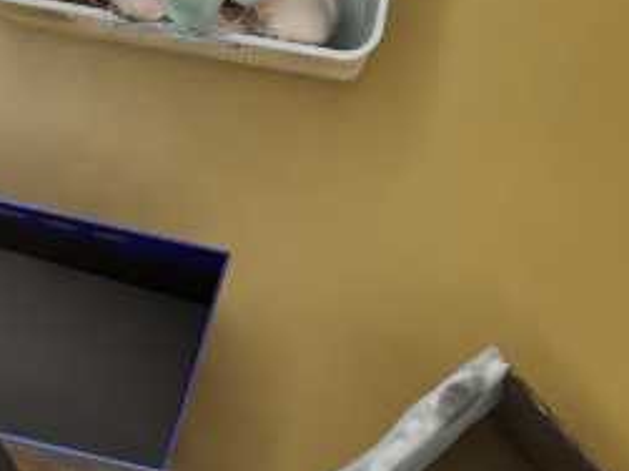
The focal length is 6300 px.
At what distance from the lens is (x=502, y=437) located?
4504 millimetres

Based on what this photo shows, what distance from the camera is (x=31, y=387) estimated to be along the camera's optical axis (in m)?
4.50

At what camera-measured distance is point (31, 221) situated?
434.9cm

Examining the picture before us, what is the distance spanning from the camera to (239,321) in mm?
4518

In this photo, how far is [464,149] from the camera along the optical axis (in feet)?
14.90

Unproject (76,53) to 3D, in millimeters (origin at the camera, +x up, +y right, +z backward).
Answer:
(131, -171, -4544)

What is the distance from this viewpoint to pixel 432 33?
455.2 centimetres

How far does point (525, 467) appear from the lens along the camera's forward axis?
4501 mm

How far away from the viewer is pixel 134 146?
4.54m

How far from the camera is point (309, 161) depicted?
453.7cm
